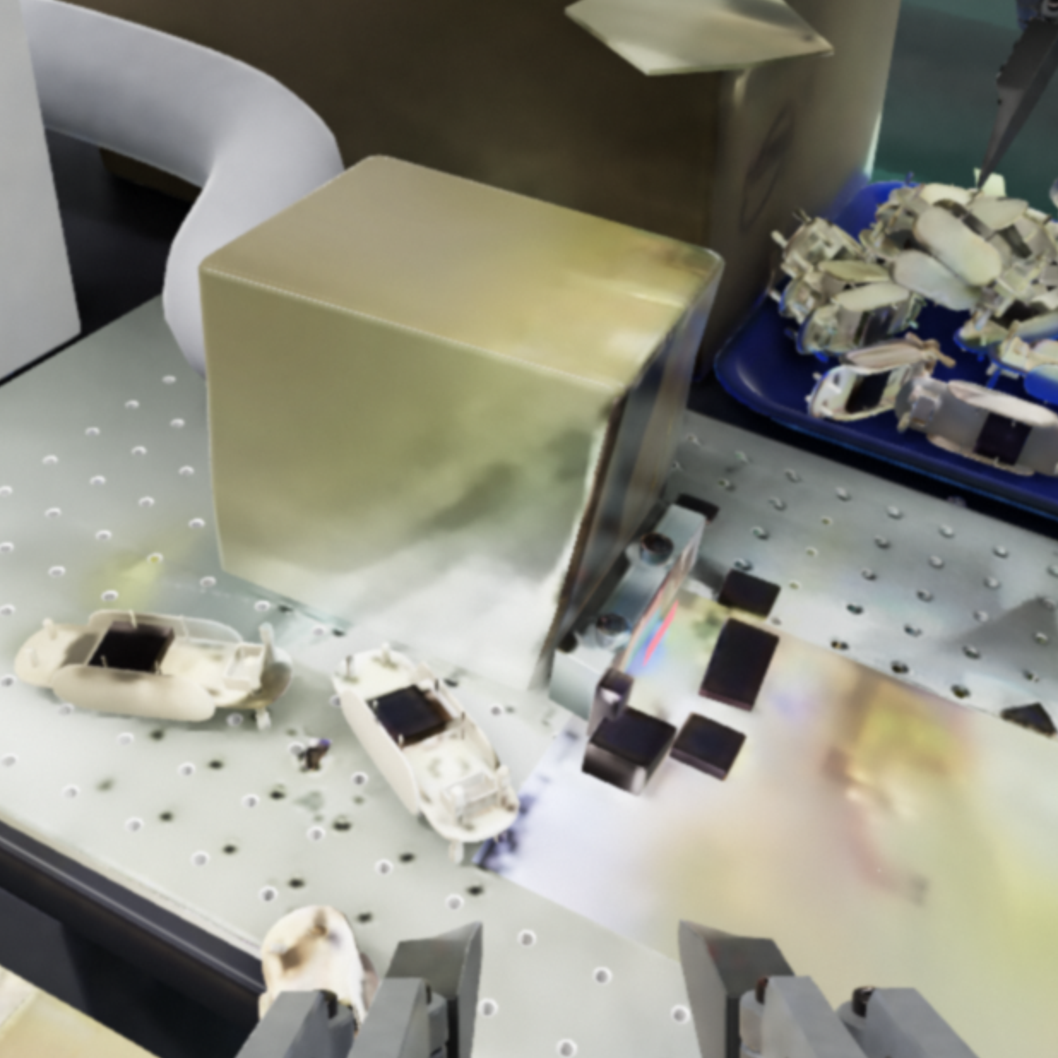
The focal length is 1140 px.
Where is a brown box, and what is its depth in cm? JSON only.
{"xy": [416, 442], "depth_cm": 36.4}
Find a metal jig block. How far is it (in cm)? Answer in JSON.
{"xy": [651, 581], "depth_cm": 42.4}
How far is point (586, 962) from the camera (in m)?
0.337
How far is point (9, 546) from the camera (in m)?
0.437
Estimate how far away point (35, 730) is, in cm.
37.5
